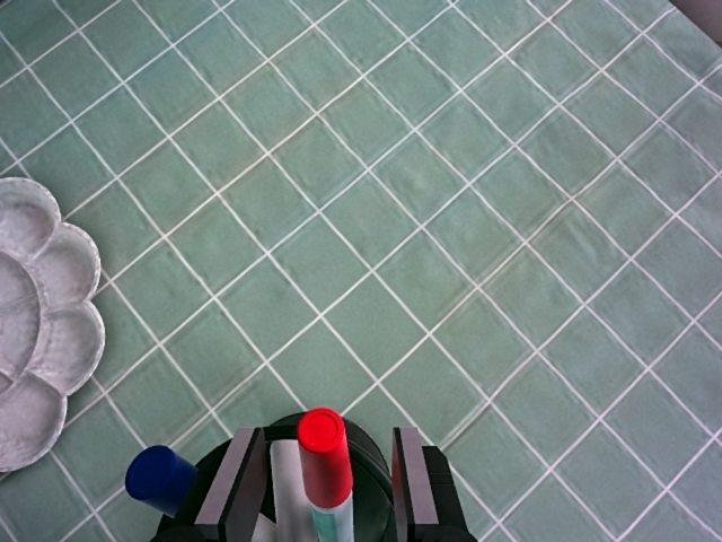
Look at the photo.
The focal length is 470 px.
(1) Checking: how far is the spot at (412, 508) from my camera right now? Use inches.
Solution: 4.0 in.
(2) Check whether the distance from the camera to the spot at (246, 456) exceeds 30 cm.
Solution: No.
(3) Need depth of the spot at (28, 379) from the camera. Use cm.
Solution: 25.6 cm.
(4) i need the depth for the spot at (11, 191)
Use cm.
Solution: 27.0 cm.
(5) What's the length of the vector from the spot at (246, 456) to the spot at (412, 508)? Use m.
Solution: 0.044 m.
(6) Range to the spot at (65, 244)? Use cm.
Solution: 26.9 cm.
